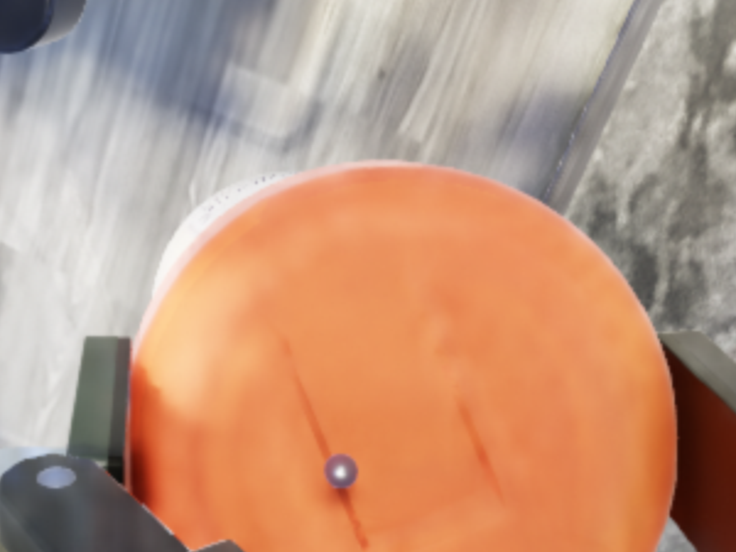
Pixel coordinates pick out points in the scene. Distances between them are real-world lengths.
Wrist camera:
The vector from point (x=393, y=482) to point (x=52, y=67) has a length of 1257 millimeters.
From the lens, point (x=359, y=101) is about 1235 millimeters away.
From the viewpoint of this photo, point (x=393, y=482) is 150 millimeters away.
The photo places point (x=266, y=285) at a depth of 144 millimeters.
